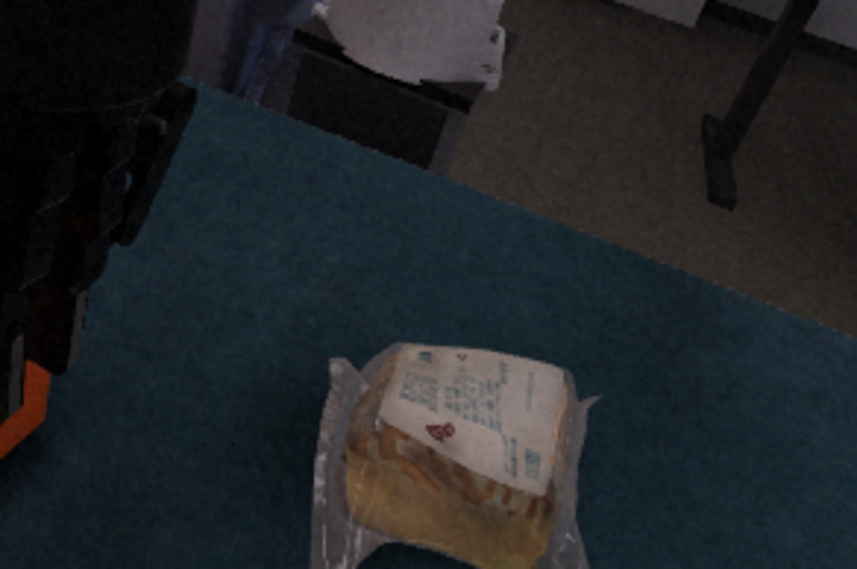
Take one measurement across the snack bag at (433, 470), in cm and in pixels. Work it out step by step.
True span ≈ 11.2 cm
Endpoints: (314, 470), (577, 470)
Apparent span = 577 − 314 = 263 px
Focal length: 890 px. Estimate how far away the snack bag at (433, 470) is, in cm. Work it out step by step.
Depth = focal length × true span / apparent span = 890 × 11.2 / 263 = 37.9 cm
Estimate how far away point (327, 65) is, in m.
0.778
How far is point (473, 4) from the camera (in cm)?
75.1
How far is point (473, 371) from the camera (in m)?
0.391
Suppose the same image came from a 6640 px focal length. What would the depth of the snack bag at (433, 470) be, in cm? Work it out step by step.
Depth = focal length × true span / apparent span = 6640 × 11.2 / 263 = 282.8 cm
